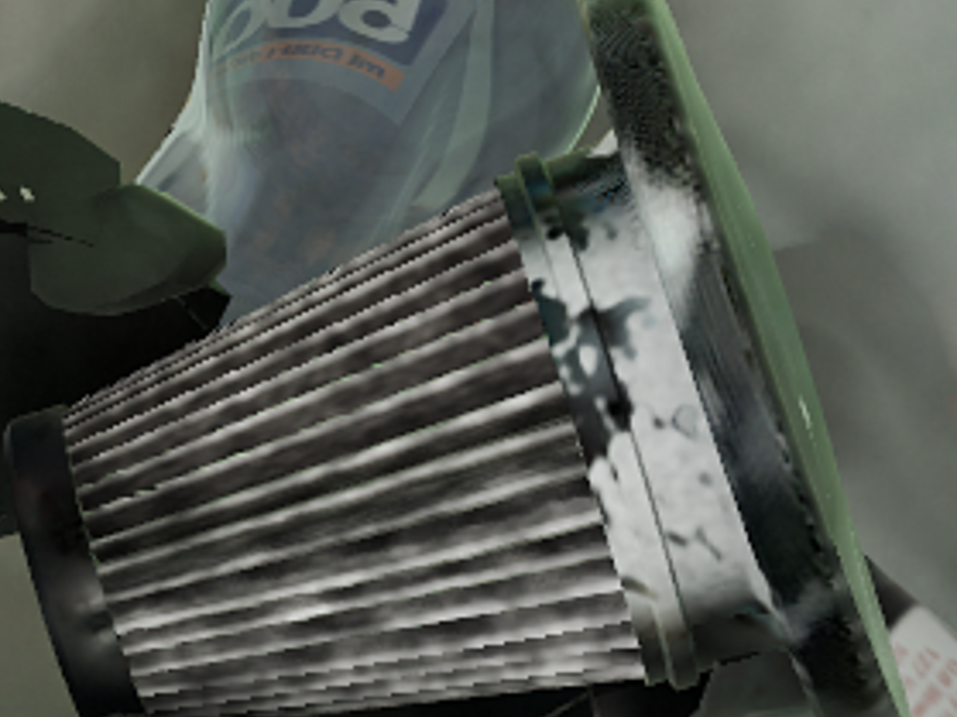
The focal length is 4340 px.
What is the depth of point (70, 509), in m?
0.40
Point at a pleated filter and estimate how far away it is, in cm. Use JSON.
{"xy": [210, 567], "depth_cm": 39.6}
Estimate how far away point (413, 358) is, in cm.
39.6
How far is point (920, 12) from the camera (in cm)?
71.9
